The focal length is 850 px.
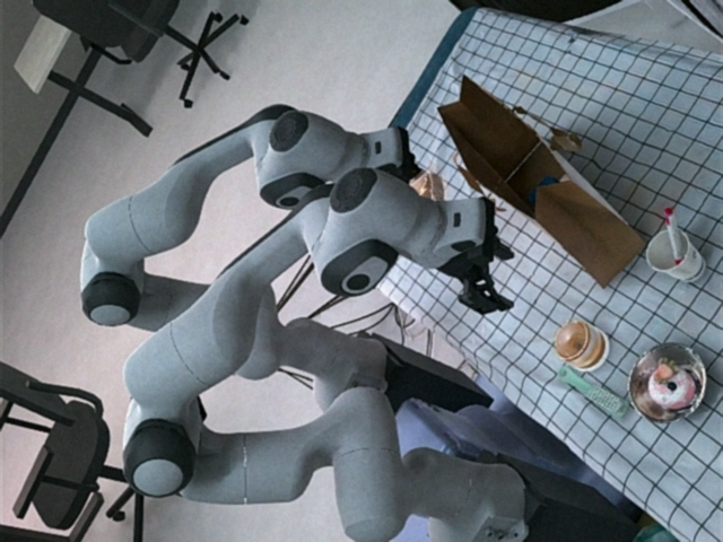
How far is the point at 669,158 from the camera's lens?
1574 millimetres

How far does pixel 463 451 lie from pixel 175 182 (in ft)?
2.540

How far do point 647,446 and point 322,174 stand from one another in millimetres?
696

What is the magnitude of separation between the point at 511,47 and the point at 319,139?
35.89 inches

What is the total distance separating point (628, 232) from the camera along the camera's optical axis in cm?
150.6

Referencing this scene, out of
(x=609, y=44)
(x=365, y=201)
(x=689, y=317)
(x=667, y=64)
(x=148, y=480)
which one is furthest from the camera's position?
(x=609, y=44)

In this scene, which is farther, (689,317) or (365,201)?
(689,317)

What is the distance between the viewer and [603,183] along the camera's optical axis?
1665 millimetres

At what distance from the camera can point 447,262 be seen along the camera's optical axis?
1.168 metres

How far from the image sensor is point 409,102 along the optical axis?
2244 millimetres

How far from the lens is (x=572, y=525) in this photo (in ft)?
5.189

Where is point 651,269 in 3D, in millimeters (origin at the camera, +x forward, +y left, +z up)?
(1516, -519, 3)

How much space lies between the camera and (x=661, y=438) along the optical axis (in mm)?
1384

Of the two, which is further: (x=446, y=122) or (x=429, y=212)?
(x=446, y=122)

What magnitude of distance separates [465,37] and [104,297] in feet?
3.905

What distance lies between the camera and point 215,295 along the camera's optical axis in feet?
3.875

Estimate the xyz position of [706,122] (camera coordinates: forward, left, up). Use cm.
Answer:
(154.3, -62.9, 27.1)
